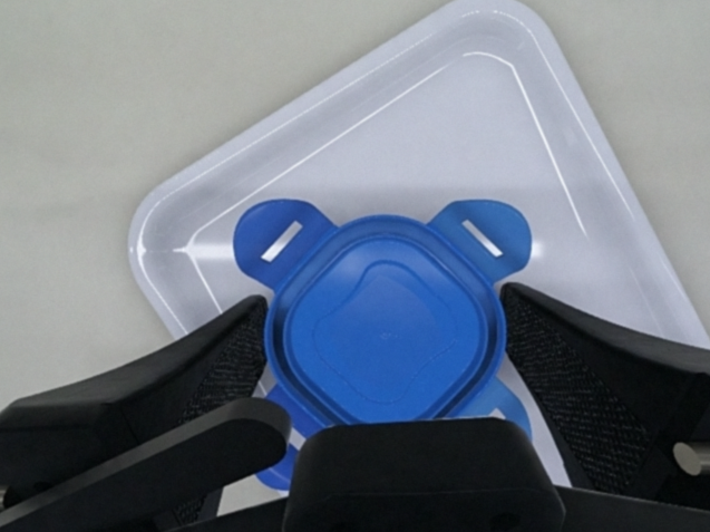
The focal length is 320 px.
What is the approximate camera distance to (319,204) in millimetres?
138

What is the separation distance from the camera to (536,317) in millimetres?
91

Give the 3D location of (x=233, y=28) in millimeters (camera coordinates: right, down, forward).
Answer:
(-50, -100, 137)

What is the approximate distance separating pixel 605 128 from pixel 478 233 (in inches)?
2.82

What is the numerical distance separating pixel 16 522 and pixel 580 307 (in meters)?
0.173

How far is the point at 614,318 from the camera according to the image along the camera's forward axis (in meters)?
0.135

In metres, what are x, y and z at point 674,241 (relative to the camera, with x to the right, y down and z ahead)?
(0.145, -0.011, 0.134)

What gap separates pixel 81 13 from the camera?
14.0 centimetres

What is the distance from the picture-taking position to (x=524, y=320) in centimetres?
9.8

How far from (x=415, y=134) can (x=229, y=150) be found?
7.6 centimetres

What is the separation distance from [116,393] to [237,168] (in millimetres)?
97

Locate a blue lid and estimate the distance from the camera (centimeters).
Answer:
(407, 346), 11.8 centimeters

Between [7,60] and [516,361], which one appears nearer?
[516,361]

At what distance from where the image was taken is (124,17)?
5.48 inches

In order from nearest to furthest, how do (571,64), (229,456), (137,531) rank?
1. (229,456)
2. (137,531)
3. (571,64)

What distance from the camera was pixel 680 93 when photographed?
12.9 cm

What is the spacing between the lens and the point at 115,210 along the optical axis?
146mm

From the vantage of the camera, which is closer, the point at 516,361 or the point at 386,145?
the point at 516,361
